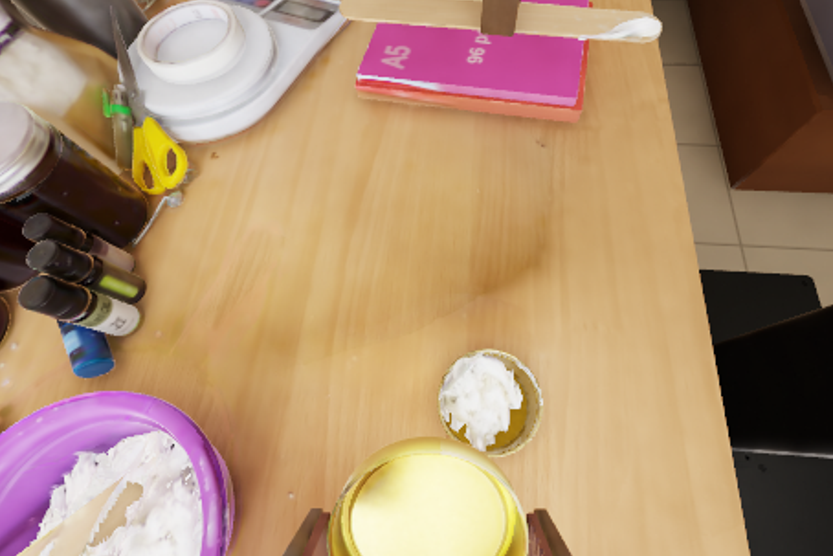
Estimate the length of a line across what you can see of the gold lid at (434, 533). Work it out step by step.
Real size ≈ 6.7 cm
Endpoints: (328, 533), (528, 533)
Apparent size = 528 − 328 = 200 px
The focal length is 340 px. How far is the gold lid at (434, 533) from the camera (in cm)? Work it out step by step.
Distance = focal length × real size ÷ apparent size = 340 × 6.7 ÷ 200 = 11.4 cm
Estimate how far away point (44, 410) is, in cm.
18.6
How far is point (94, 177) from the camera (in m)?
0.258
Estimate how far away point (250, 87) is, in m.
0.312
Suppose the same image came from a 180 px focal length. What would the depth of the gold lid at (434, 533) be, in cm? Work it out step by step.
Distance = focal length × real size ÷ apparent size = 180 × 6.7 ÷ 200 = 6.0 cm
